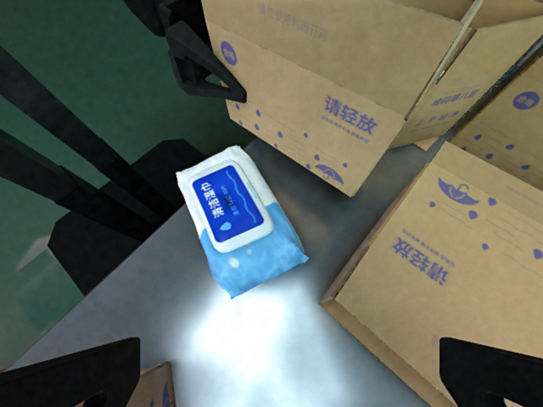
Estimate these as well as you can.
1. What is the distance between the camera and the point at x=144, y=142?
123.9 cm
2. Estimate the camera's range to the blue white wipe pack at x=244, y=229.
20.8 cm
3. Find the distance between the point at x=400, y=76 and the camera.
11.2 cm
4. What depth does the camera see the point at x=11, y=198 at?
110.1 cm
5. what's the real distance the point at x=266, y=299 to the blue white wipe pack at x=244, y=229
8.0 cm
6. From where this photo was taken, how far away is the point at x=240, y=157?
25.6 cm
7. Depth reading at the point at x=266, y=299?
22.6 cm
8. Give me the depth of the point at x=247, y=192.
23.1 cm
